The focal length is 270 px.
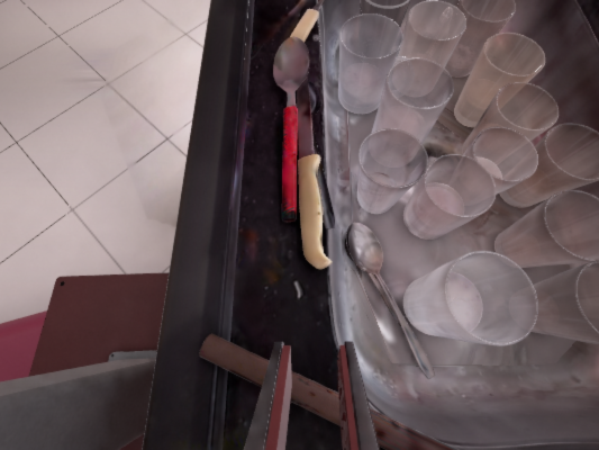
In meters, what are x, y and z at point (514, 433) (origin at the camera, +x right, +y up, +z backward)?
(0.166, -0.160, -0.199)

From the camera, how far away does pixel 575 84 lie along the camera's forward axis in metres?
0.33

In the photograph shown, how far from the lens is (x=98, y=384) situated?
1.590 feet

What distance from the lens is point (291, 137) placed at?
0.24m

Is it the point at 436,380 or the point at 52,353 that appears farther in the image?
the point at 52,353

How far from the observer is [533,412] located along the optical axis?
0.23 metres

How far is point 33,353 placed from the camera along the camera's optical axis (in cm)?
105.4

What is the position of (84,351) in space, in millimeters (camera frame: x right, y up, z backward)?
(-547, -326, -751)

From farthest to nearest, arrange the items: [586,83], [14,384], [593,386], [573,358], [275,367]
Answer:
1. [14,384]
2. [586,83]
3. [573,358]
4. [593,386]
5. [275,367]

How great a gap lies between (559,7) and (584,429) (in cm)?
50.6

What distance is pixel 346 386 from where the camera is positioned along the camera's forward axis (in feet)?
0.30

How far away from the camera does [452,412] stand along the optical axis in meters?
0.24

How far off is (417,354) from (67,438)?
20.18 inches

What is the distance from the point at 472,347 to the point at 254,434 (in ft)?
1.02

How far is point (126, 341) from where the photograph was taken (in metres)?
0.75

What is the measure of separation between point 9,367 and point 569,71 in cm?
169.6

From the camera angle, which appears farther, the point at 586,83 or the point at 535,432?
the point at 586,83
